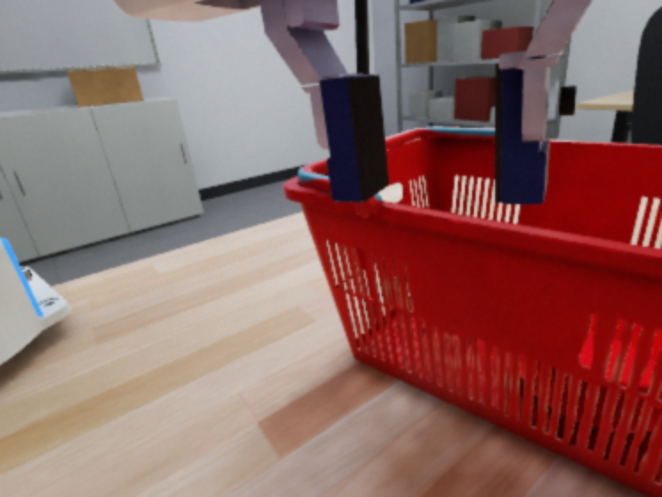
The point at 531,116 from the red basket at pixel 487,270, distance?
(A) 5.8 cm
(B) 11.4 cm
(B)
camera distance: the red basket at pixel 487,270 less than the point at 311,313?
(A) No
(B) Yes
(B)
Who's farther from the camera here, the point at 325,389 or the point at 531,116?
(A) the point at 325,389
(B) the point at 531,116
(A)
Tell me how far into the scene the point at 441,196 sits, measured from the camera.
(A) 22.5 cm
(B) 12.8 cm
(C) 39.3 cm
(C)
